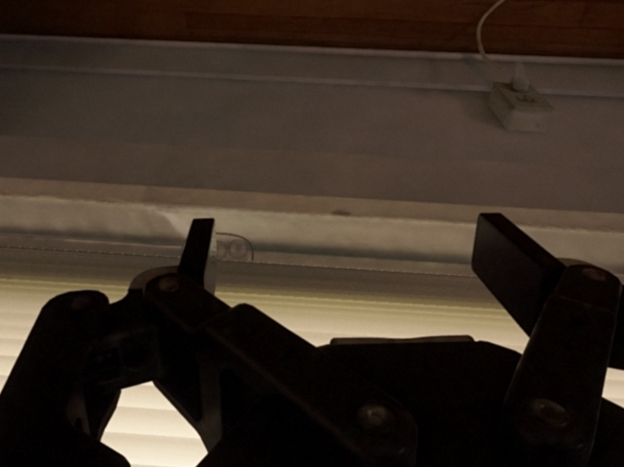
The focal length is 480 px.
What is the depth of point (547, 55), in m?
1.05
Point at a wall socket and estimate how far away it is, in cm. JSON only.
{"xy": [515, 116], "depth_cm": 78.0}
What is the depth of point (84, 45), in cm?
109.8
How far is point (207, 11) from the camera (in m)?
1.06
